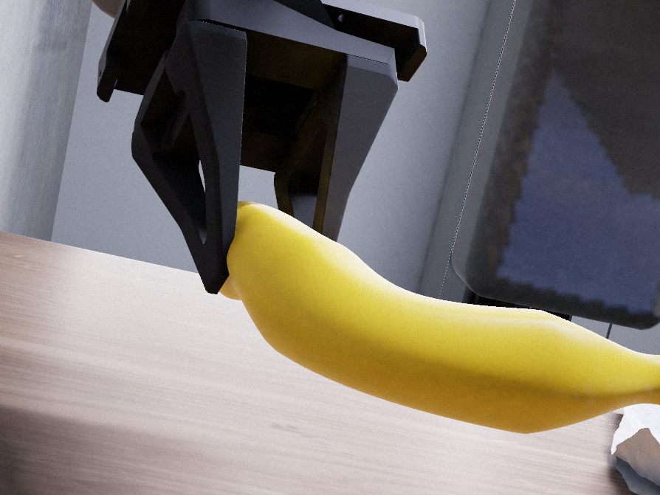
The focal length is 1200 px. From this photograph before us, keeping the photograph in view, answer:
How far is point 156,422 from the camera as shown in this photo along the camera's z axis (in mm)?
462

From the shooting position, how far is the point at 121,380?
0.502 m

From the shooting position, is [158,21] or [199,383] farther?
[199,383]

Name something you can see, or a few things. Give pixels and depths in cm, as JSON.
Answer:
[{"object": "yellow toy banana", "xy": [555, 389], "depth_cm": 30.8}]

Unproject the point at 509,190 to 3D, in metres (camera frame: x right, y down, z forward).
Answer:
(0.135, -0.043, 0.906)

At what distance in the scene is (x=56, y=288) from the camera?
2.053 ft

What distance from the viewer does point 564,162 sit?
904 mm

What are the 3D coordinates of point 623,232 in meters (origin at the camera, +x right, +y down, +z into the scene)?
(0.225, -0.011, 0.919)

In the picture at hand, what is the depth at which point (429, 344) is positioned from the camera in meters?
0.306

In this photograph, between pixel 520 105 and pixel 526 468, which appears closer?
pixel 526 468

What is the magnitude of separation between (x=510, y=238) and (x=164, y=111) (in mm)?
548

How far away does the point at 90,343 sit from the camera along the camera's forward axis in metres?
0.544

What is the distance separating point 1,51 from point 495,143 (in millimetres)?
1480

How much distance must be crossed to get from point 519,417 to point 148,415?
198mm

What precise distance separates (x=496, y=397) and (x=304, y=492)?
14.0 centimetres

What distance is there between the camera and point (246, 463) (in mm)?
441

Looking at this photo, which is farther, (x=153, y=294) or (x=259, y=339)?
(x=153, y=294)

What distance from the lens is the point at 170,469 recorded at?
419mm
